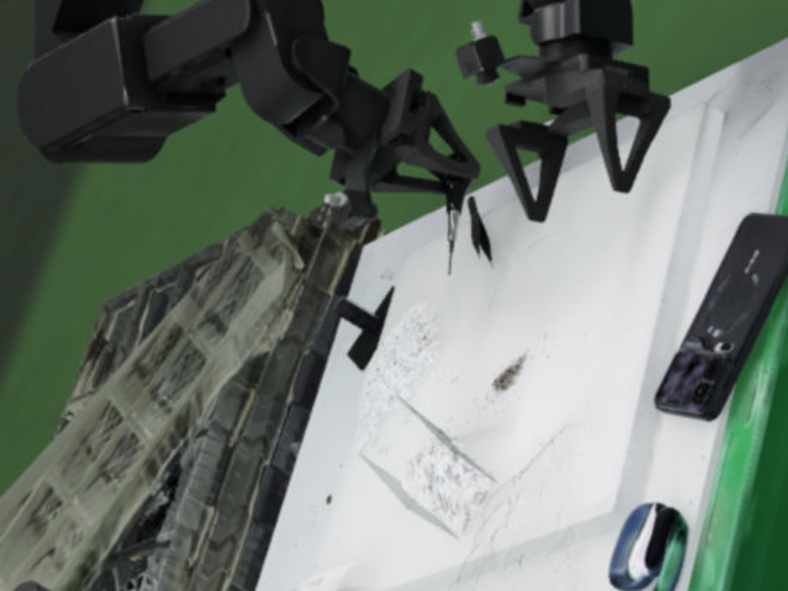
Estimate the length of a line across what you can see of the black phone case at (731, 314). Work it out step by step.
True size: about 16.7 cm
Edge pixels: (681, 416), (781, 214)
Size in the image = sqrt((781 - 681)^2 + (416 - 214)^2) = 225 px
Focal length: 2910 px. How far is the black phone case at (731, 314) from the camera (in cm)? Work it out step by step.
Depth = focal length * true size / size in the image = 2910 * 16.7 / 225 = 216.0 cm
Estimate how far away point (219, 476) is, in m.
2.56
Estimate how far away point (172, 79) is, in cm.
242.6
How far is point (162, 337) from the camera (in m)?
2.70
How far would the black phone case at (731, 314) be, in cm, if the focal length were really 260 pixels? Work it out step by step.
Depth = focal length * true size / size in the image = 260 * 16.7 / 225 = 19.3 cm
